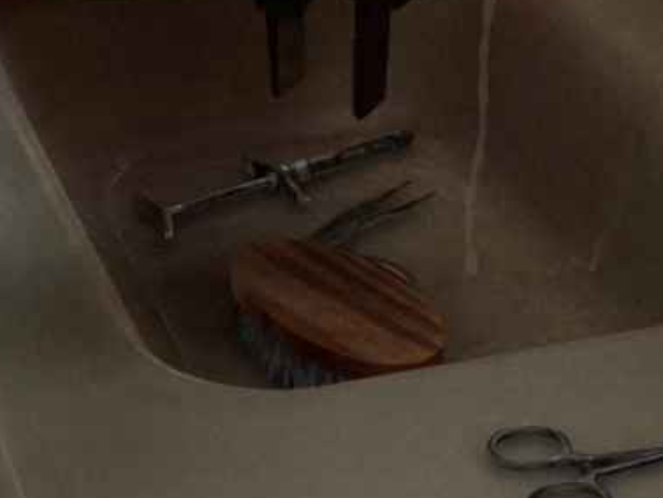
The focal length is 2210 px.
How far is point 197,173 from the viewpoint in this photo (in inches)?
48.60

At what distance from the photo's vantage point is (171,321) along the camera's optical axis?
43.24 inches

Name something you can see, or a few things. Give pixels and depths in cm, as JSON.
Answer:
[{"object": "silver metal syringe", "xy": [296, 173], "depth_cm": 121.5}, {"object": "silver tweezers", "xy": [345, 220], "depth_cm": 117.7}, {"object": "wooden scrub brush", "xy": [361, 300], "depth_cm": 104.9}]

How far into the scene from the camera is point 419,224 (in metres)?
1.188

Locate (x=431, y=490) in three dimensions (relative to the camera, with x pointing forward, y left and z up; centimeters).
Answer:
(81.4, -3.7, -8.9)

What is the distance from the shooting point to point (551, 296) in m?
1.125

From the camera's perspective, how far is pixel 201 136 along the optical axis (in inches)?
49.65

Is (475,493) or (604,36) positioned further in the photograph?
(604,36)

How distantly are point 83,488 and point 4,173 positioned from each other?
25.2 centimetres

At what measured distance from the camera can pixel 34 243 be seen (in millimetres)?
967

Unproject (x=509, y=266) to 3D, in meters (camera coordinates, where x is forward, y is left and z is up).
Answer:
(1.151, -0.092, -0.009)

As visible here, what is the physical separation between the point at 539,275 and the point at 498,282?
0.023 m

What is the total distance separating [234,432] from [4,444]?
0.087 meters

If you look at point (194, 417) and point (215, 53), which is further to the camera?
point (215, 53)

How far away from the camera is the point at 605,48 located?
116.4cm

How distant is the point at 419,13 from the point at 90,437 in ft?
1.695

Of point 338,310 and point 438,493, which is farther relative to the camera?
point 338,310

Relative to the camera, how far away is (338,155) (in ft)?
4.043
